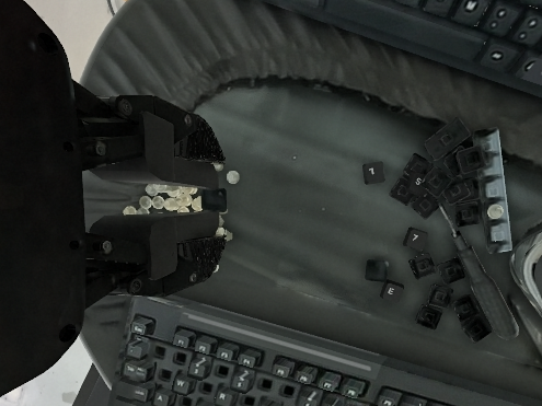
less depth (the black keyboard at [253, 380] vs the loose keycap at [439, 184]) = the loose keycap
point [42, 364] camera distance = 69 mm
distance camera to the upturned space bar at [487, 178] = 180 mm
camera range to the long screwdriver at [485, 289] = 165 mm
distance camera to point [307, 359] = 203 mm
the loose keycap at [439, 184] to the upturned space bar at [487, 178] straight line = 44 mm
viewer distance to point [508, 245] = 171 mm
